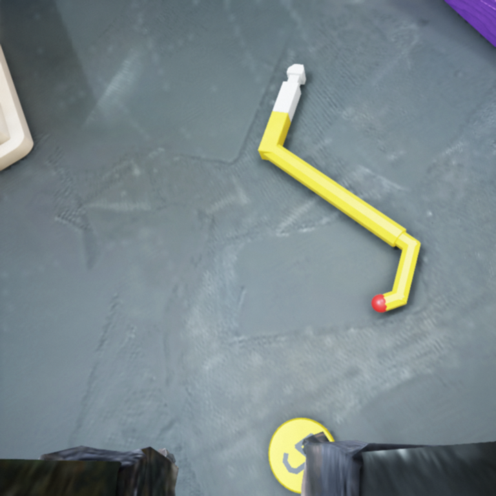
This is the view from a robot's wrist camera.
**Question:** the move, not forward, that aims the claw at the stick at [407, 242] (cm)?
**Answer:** 6.3 cm to the right / 4.8 cm up

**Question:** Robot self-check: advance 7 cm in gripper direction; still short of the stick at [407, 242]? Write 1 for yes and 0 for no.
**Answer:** 1

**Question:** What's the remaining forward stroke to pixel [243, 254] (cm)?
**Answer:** ~11.5 cm

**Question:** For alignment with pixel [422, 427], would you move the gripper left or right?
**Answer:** Right

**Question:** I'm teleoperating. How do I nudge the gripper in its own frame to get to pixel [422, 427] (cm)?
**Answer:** 6.2 cm to the right / 1.8 cm down / 7.5 cm forward

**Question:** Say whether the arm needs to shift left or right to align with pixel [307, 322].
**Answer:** Right

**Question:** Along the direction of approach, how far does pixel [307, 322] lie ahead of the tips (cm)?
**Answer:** ~9.7 cm

